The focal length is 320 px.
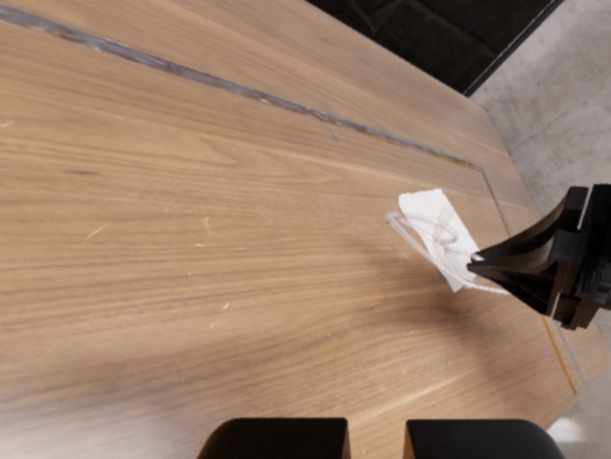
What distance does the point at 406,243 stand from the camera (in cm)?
40.8

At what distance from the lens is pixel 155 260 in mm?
251

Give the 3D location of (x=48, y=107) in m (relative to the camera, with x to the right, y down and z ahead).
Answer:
(-0.177, -0.083, 0.274)

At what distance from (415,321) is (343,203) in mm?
162

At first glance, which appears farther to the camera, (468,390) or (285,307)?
(468,390)

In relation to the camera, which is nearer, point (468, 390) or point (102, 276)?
point (102, 276)

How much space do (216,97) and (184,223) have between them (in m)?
0.156

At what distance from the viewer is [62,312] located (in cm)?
21.0

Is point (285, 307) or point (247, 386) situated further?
point (285, 307)

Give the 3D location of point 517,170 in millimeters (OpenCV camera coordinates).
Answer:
(579, -154, 806)

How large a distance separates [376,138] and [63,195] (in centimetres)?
38.5

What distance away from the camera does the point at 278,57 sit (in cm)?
46.3

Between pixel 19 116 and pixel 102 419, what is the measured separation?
20.8 cm

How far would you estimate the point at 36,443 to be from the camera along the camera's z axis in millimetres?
176

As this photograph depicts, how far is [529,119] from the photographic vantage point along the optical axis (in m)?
0.794

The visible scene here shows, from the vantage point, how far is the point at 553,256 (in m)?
0.173

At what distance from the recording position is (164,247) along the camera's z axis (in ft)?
0.848
